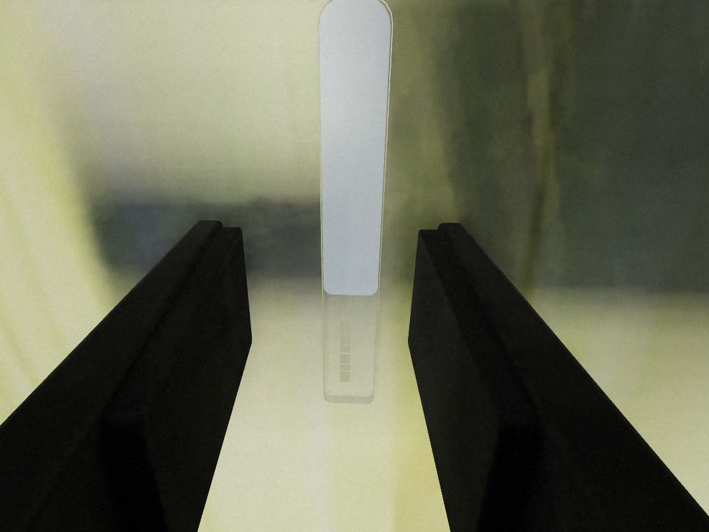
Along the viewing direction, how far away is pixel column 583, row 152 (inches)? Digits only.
3.4
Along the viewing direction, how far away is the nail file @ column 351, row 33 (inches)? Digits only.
2.9
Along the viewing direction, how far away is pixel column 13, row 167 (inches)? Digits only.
3.6
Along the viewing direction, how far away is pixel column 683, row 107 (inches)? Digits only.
3.2
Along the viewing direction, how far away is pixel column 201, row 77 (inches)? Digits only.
3.2
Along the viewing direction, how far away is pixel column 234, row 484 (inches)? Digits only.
5.3
